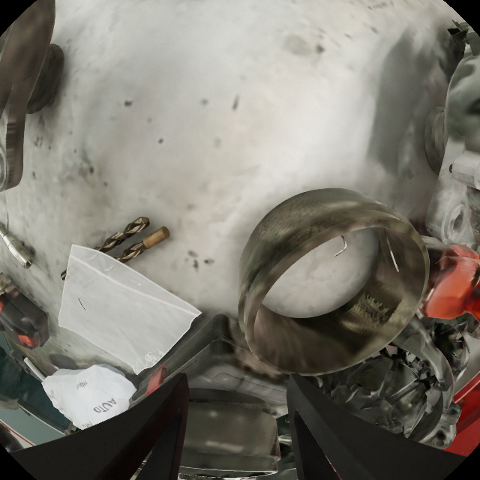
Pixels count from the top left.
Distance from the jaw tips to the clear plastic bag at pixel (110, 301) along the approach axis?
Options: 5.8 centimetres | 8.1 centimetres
8.1 centimetres
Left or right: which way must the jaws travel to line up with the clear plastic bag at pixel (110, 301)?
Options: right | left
left
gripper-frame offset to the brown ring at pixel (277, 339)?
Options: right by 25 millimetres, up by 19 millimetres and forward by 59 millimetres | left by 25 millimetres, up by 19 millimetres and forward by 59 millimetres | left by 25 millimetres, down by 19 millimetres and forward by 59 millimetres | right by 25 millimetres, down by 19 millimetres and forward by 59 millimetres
right by 25 millimetres, down by 19 millimetres and forward by 59 millimetres
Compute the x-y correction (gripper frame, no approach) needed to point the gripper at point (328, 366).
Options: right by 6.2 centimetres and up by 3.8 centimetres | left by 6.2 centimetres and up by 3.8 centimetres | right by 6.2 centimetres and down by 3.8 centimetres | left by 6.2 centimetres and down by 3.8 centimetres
right by 6.2 centimetres and down by 3.8 centimetres
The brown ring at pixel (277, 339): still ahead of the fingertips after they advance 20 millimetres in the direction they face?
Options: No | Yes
Yes
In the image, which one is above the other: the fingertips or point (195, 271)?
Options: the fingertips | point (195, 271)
point (195, 271)
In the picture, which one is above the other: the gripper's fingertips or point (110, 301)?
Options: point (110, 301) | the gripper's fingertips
point (110, 301)
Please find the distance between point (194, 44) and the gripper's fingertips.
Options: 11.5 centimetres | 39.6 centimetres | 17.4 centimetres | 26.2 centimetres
17.4 centimetres
